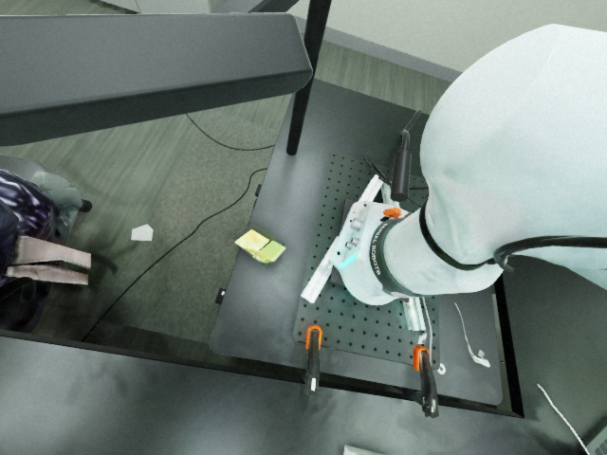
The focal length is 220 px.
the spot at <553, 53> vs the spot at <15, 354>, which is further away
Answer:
spot at <15, 354>
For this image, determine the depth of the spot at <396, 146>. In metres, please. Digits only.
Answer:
0.625
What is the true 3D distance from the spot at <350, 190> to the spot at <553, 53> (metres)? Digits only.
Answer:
0.438
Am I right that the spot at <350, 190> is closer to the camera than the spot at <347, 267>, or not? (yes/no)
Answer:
No
